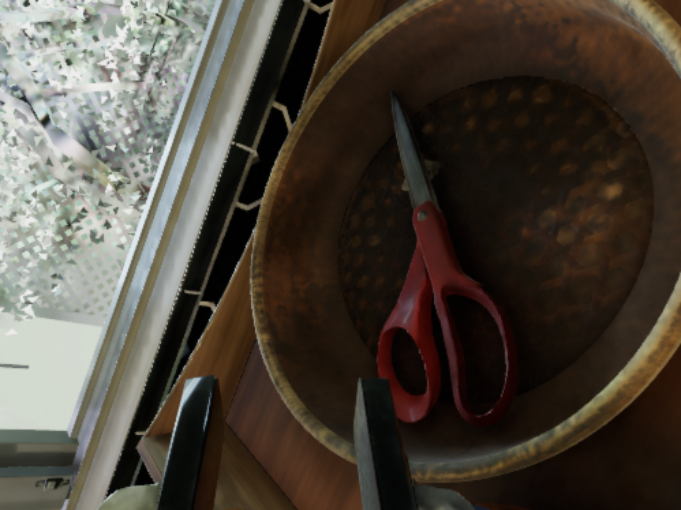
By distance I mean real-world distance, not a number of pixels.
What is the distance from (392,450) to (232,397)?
13.13 inches

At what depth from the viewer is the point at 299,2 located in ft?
1.566

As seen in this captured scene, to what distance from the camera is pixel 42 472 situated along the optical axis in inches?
20.02

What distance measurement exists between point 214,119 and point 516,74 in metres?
0.326

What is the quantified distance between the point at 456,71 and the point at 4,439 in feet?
1.896

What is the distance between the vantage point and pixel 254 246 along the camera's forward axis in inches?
13.15

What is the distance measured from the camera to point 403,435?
0.861 feet

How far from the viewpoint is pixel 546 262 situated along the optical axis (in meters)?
0.252

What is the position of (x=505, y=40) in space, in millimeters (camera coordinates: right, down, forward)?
(89, -119, 287)

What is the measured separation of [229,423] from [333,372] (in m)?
0.145

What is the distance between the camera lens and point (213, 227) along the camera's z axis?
48.0 cm

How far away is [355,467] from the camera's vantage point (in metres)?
0.307

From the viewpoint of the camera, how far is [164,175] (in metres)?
0.560

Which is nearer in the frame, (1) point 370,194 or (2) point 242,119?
(1) point 370,194

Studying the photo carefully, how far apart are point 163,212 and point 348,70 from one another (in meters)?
0.317

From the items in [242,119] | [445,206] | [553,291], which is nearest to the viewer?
[553,291]

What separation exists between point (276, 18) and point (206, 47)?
124 mm

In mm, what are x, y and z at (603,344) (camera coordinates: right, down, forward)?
(108, 37, 222)

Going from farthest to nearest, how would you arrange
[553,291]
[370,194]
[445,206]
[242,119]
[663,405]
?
[242,119] → [370,194] → [445,206] → [553,291] → [663,405]

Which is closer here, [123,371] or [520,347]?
[520,347]

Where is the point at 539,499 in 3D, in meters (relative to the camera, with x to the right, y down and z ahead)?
(0.087, 0.109, 0.235)

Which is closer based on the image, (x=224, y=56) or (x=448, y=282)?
(x=448, y=282)

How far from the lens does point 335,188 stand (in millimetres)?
360
